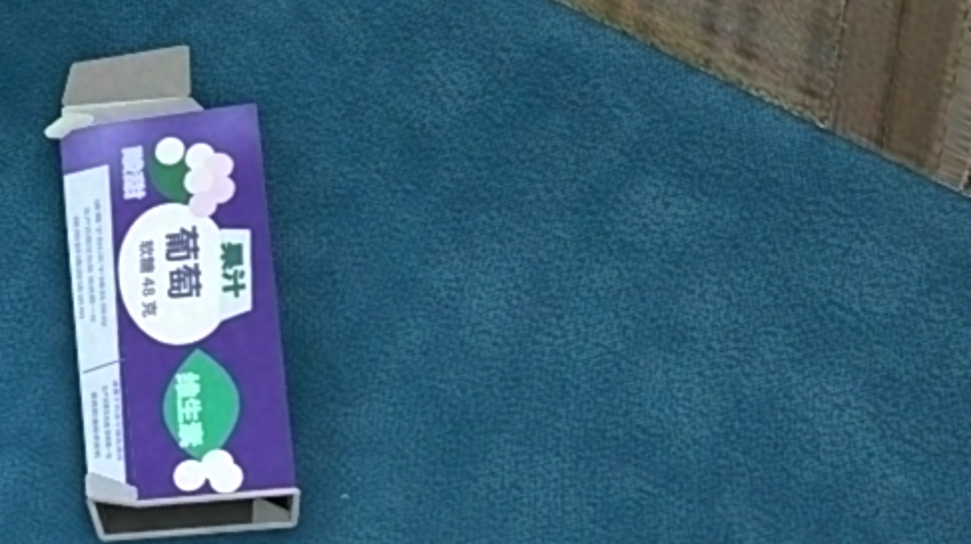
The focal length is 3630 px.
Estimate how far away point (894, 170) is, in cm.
138.5
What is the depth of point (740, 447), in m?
1.305
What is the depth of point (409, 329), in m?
1.344
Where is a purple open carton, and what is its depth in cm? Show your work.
Pixel: (164, 214)
Edges: (73, 304), (275, 282)
Size in pixels = √((275 − 73)² + (304 − 282)²) = 203 px
True size ≈ 7.5 cm
Distance = focal length × true size ÷ size in pixels = 3630 × 7.5 ÷ 203 = 134.1 cm
